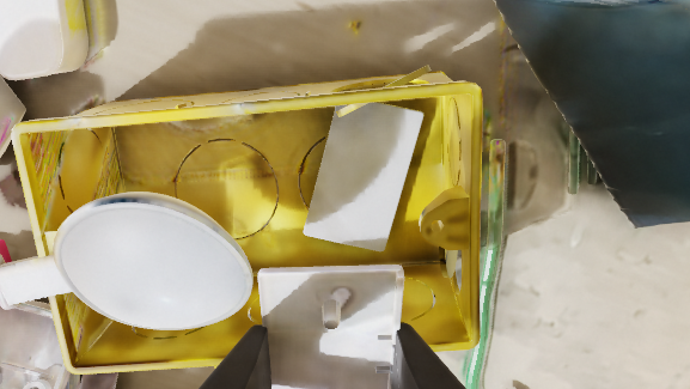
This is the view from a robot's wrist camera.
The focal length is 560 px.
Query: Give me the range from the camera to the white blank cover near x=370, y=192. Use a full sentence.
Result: The image puts the white blank cover near x=370, y=192 at a depth of 16.2 cm.
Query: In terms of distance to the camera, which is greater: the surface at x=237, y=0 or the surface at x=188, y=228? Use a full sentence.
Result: From the camera's viewpoint, the farther of the surface at x=237, y=0 and the surface at x=188, y=228 is the surface at x=237, y=0.
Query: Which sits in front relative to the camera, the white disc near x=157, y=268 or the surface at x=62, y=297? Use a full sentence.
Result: Between the white disc near x=157, y=268 and the surface at x=62, y=297, the one that comes first in depth is the white disc near x=157, y=268.
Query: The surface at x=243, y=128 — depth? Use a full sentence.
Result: The distance from the camera to the surface at x=243, y=128 is 16.4 cm.
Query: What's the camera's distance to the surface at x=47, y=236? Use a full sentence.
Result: In camera coordinates, the surface at x=47, y=236 has a depth of 12.7 cm.
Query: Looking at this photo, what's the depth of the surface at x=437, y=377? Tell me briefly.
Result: The depth of the surface at x=437, y=377 is 8.2 cm.
